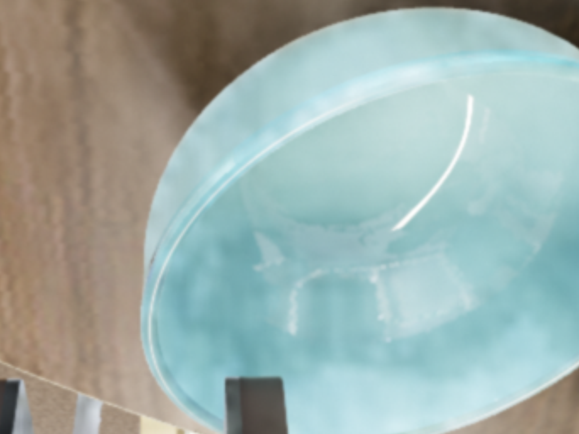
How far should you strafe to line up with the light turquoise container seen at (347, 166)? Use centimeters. 4 cm to the right
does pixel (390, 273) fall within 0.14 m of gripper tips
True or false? True
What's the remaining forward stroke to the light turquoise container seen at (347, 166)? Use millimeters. 55 mm
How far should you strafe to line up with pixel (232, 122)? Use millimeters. 13 mm to the right
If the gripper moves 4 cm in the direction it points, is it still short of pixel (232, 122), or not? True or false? False
